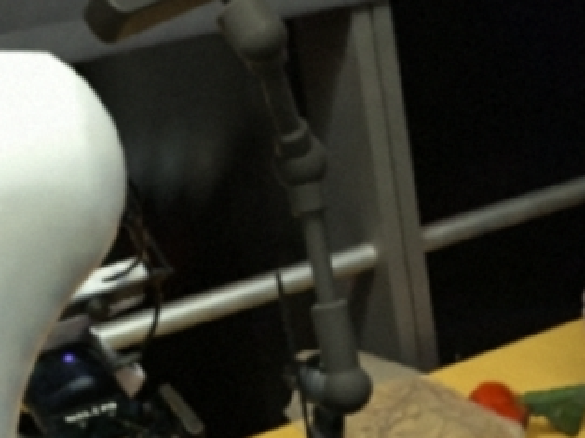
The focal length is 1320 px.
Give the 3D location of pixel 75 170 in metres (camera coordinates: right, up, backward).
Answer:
(-0.083, 0.018, -0.499)

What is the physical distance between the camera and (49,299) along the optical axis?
0.516 meters

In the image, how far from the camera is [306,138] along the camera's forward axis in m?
0.858

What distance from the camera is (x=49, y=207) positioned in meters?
0.496

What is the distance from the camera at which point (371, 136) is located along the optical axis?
1814 millimetres

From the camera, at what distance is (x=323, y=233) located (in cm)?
87.7

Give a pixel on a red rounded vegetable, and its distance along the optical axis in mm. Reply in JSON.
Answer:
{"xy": [492, 396], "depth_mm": 1541}

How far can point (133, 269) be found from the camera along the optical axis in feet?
3.398

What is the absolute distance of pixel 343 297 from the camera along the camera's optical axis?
198.9cm

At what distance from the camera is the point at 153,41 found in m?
1.623
